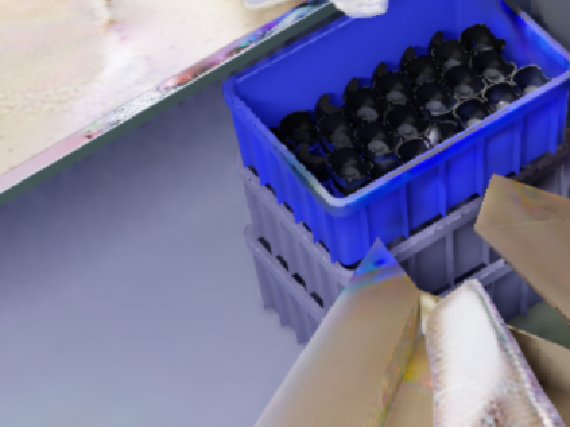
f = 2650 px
Operator: Check: the black loudspeaker half shell near [500, 69] nearer than 10 meters to camera?
Robot: Yes
Operator: How far into the scene is the spot at pixel [73, 255], counting from the camera? A rough figure will do.
Robot: 5.1 meters
Operator: Find the depth of the spot at pixel [205, 284]. A rough figure will do.
Robot: 5.0 meters
Operator: What's the distance from my viewpoint to the spot at pixel [245, 162]? A rough figure will do.
Robot: 4.7 meters
Operator: Is the separation between the spot at pixel [150, 31] and the camera under 2 meters?
Robot: No
Operator: If I'm looking through this camera, how far away is the spot at pixel [231, 309]? A rough figure will do.
Robot: 5.0 meters
Operator: In this image, is the spot at pixel [404, 350] over 9 meters away from the camera?
Robot: No
Operator: Give the depth of the spot at pixel [85, 379] relative to the camera. A rough figure will do.
Robot: 4.9 meters
